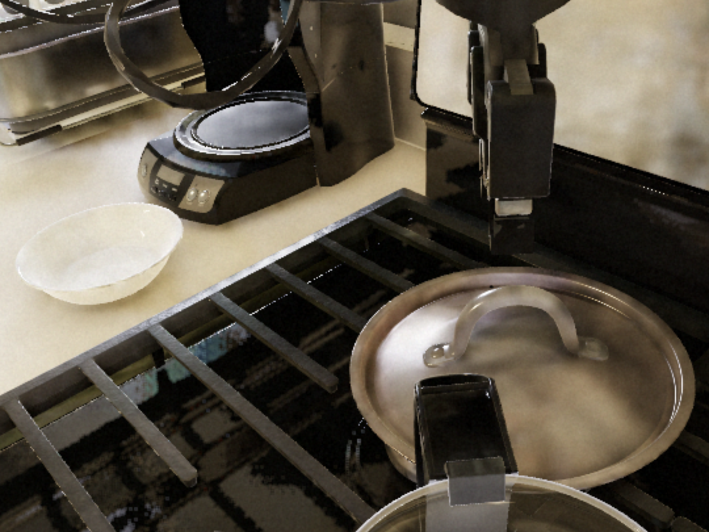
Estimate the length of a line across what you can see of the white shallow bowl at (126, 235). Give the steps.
Physical span ≈ 13.1 cm
Opposite edges: (18, 275), (182, 234)
Span in pixels = √((182 - 18)² + (275 - 234)²) = 169 px
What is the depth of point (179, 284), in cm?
67.3
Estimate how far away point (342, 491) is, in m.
0.418
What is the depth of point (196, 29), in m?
0.856
